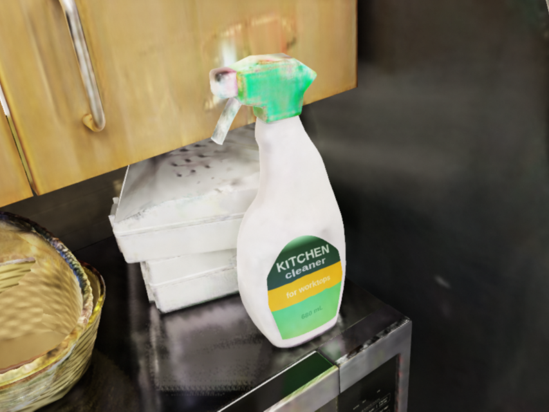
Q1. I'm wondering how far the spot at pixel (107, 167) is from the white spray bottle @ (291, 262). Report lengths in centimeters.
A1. 17.5

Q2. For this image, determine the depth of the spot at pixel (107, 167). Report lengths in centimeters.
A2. 45.6

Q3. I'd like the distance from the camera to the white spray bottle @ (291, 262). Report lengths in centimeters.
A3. 48.0

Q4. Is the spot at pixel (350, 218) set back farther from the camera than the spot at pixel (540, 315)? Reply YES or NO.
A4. YES

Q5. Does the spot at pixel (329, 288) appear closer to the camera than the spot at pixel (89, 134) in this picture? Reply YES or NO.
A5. NO

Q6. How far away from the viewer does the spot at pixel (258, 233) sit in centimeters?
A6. 46.8

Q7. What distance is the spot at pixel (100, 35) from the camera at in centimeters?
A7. 41.3

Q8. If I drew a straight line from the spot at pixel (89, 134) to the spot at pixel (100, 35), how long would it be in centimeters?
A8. 7.7

